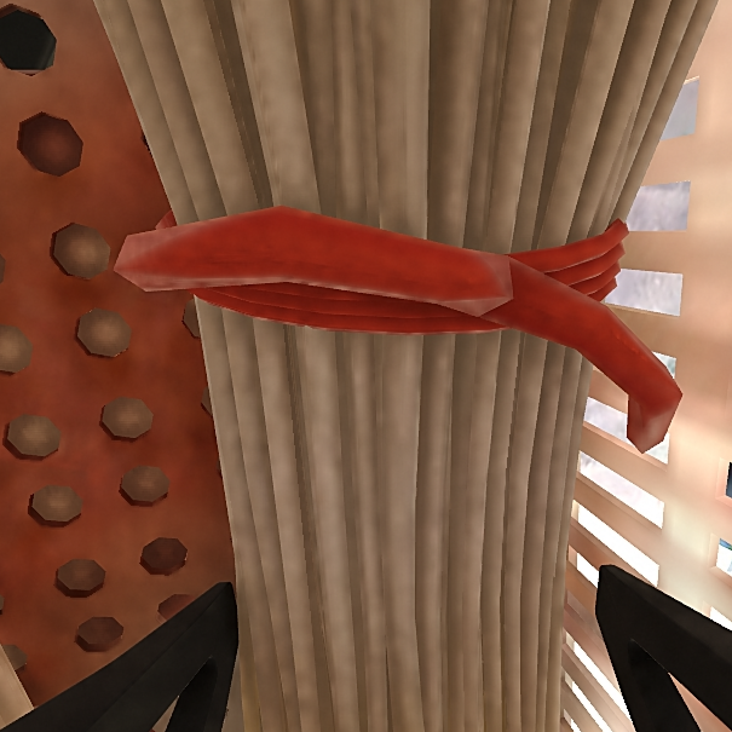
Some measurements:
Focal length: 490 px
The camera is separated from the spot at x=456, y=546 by 0.08 m.
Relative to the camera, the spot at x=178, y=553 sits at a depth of 0.15 m.
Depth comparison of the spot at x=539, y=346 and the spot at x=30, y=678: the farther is the spot at x=30, y=678.
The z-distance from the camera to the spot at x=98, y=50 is 0.11 m.
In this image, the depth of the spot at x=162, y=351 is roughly 0.12 m.
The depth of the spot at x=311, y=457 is 0.07 m.
